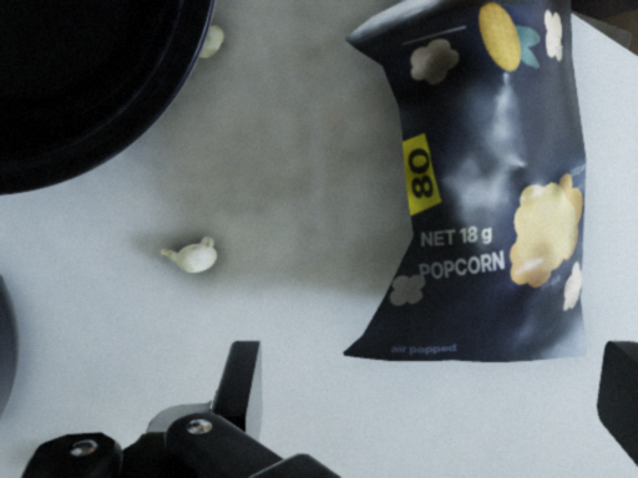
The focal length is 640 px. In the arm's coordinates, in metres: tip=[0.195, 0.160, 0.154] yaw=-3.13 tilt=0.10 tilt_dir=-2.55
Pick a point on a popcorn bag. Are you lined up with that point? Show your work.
Popcorn bag: at (481, 121)
Where the gripper would land: (345, 242)
Gap right in the image: about 0.042 m
Gap up in the image: about 0.060 m
Image right, in the arm's axes = (cos(yaw), sin(yaw)) = (cos(-3.13), sin(-3.13)) = (-1.000, -0.012)
Image up, in the arm's axes = (-sin(yaw), cos(yaw)) = (0.012, -1.000)
Move = gap right * image right + gap up * image up = 0.042 * (-1.000, -0.012) + 0.060 * (0.012, -1.000) = (-0.041, -0.061) m
Target = tip + move = (0.195, 0.160) + (-0.041, -0.061) = (0.154, 0.099) m
Length of the move = sqrt((-0.041)^2 + (-0.061)^2) = 0.073 m
Lined up (within 0.02 m)? 0.073 >= 0.02, so no
